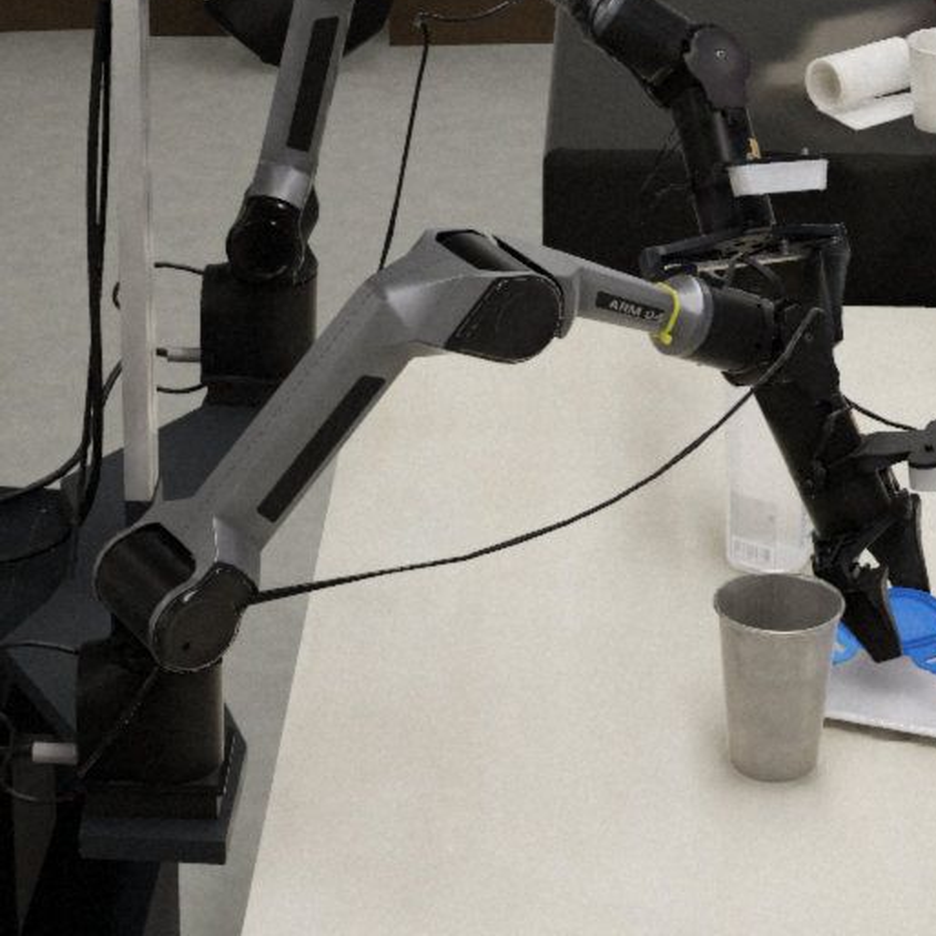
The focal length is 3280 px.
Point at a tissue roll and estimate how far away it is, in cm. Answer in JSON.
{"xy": [849, 84], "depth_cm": 309.0}
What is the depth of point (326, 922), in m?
2.073
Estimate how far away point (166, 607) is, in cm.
204.0
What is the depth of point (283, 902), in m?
2.093
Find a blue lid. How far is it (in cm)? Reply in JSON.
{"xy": [918, 623], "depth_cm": 235.0}
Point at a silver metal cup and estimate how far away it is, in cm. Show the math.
Location: (771, 676)
Endpoints: (778, 570), (778, 782)
Apparent size = 782 − 570 = 212 px
Actual size ≈ 14.3 cm
Distance = focal length × actual size ÷ apparent size = 3280 × 14.3 ÷ 212 = 221.2 cm
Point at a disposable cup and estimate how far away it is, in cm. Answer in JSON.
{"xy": [933, 51], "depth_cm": 308.4}
